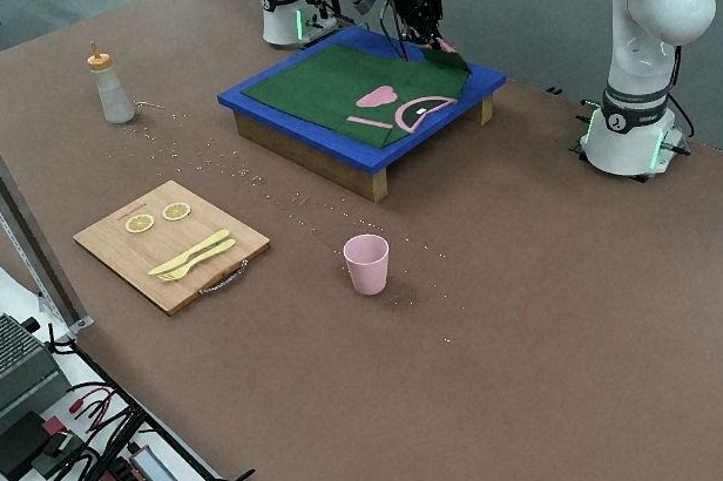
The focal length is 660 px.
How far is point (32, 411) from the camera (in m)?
1.014
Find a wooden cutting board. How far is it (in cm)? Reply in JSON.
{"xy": [160, 245], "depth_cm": 128.1}
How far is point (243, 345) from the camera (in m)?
1.106
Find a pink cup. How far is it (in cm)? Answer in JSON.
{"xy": [373, 252], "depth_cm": 117.5}
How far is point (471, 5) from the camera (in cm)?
238.9
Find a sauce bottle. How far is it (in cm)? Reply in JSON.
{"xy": [116, 95], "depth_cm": 161.4}
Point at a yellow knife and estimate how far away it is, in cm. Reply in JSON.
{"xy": [208, 241], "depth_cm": 127.1}
